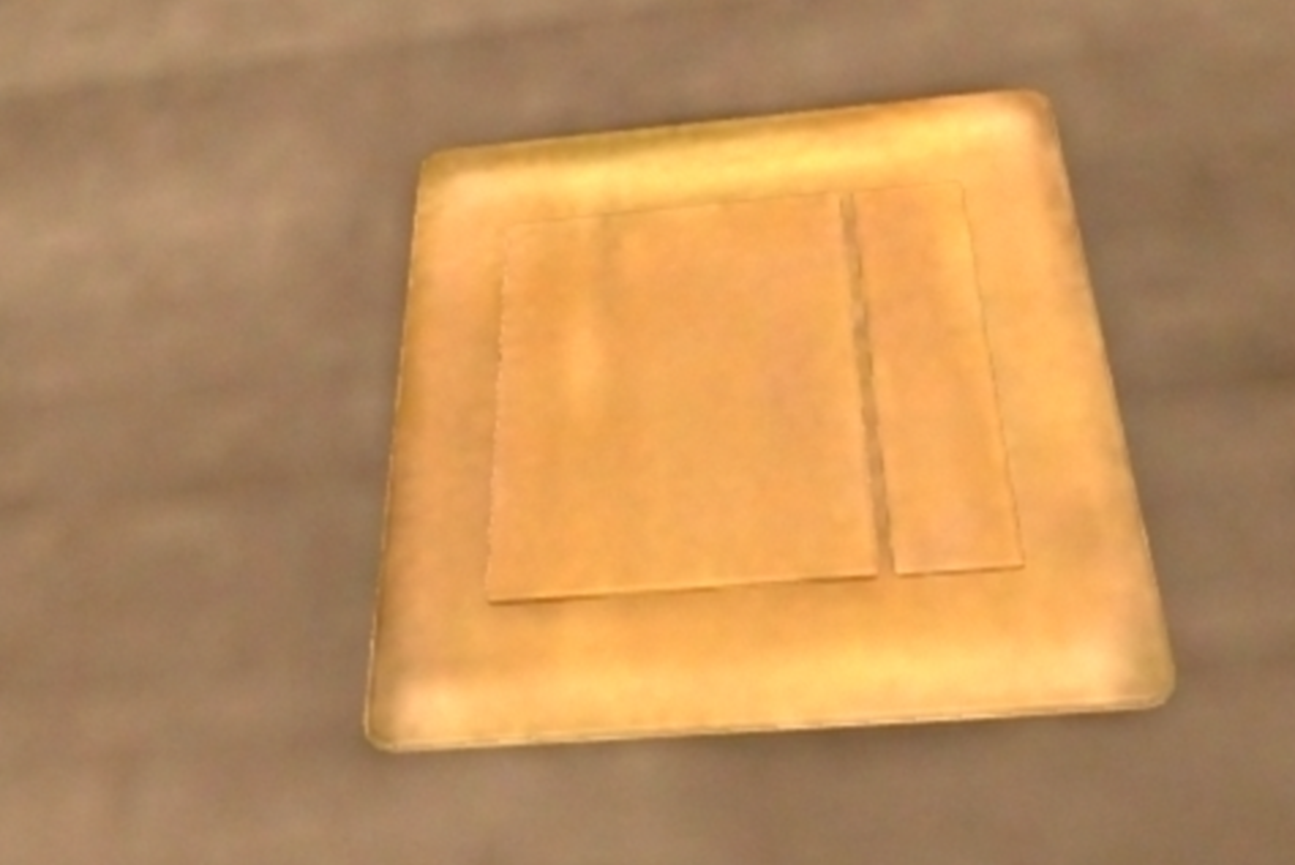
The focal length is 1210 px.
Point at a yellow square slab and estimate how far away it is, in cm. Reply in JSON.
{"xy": [1053, 391], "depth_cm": 19.8}
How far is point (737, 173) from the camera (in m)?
0.23
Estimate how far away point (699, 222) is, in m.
0.22
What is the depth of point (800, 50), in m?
0.24
